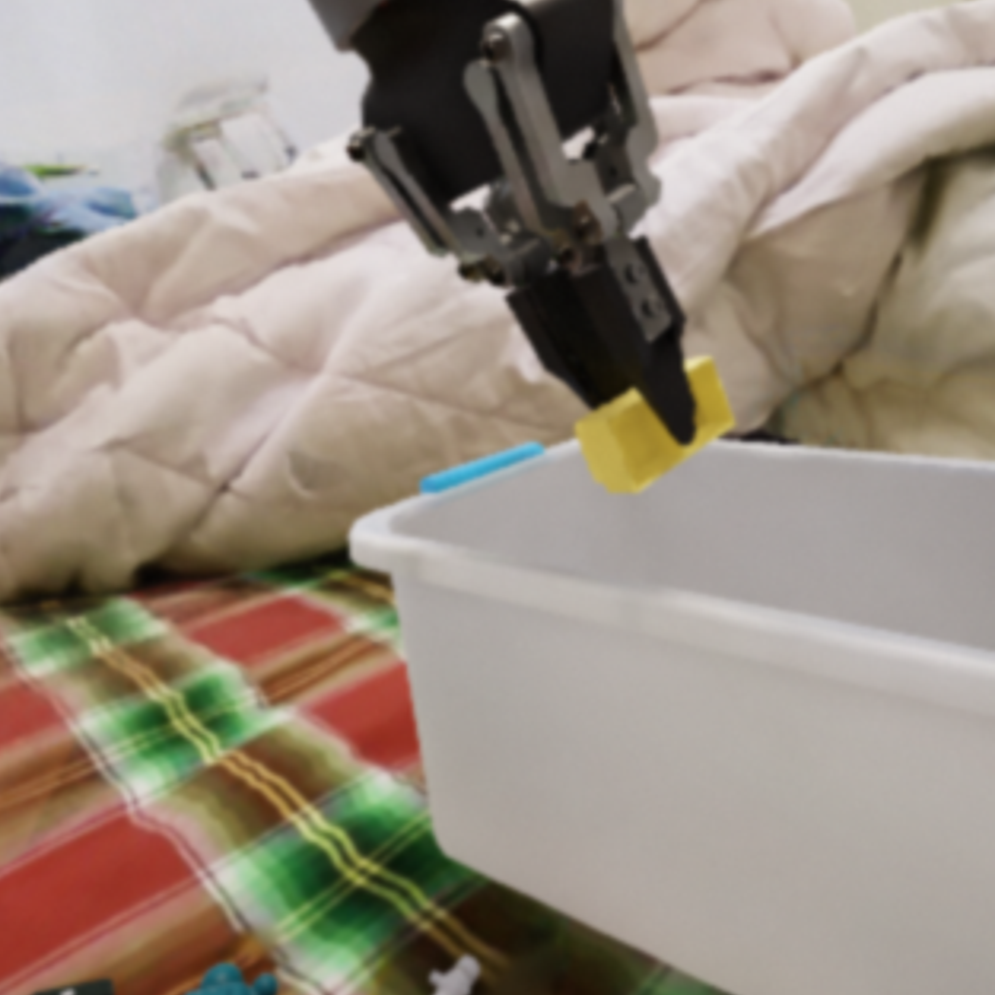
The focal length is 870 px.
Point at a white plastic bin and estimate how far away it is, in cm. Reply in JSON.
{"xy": [758, 672], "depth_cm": 22.4}
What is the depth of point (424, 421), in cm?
59.6
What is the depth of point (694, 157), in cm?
60.4
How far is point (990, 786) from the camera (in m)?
0.195
